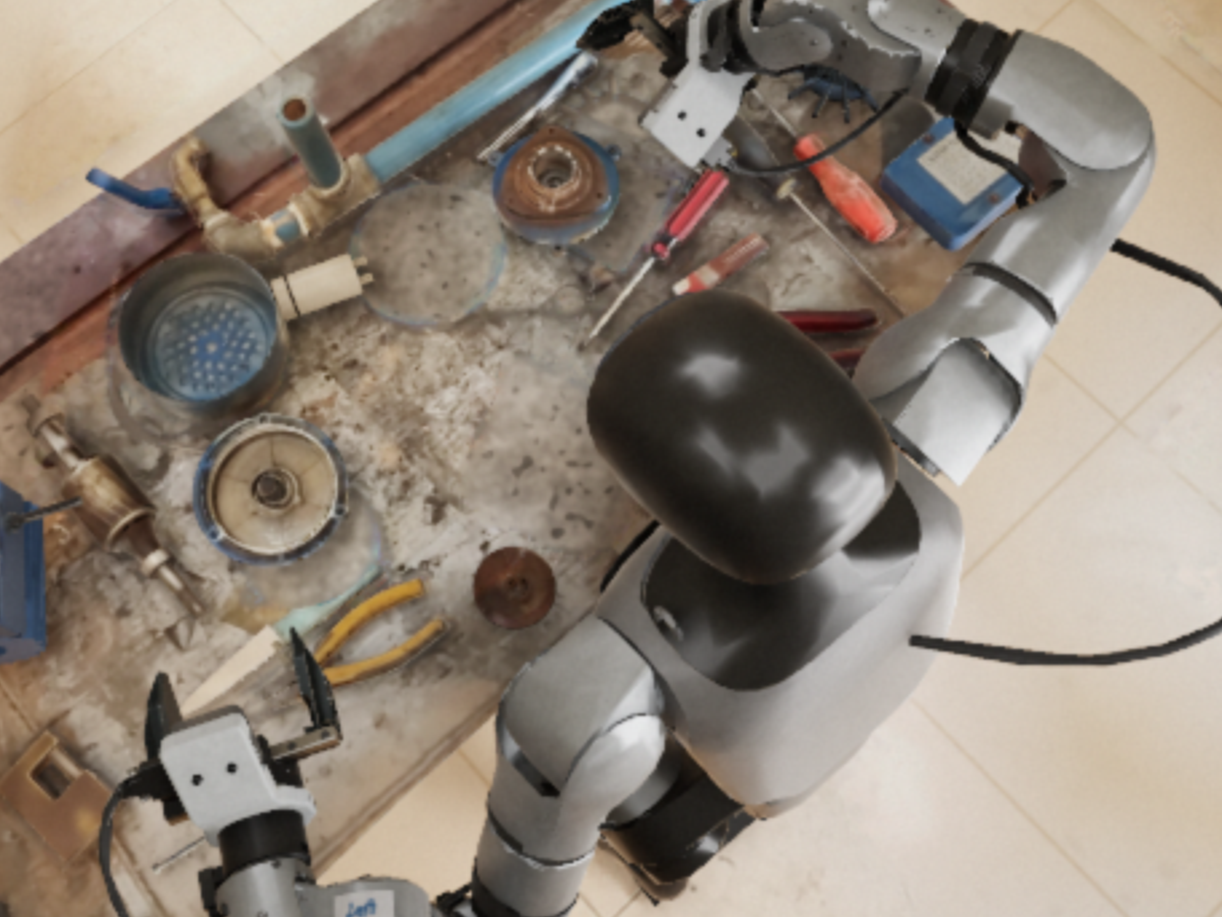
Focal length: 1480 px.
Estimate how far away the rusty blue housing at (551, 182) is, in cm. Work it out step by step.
Actual size ≈ 9.5 cm
Edges: (530, 241), (570, 131)
Apparent size = sqrt((570 - 530)^2 + (241 - 131)^2) = 117 px
Depth = focal length * actual size / apparent size = 1480 * 9.5 / 117 = 120.2 cm
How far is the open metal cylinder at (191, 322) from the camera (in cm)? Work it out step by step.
Actual size ≈ 13.3 cm
Edges: (143, 273), (264, 395)
Apparent size = sqrt((264 - 143)^2 + (395 - 273)^2) = 172 px
Depth = focal length * actual size / apparent size = 1480 * 13.3 / 172 = 114.4 cm
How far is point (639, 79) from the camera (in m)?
1.215
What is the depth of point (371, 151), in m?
1.167
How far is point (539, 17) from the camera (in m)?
1.249
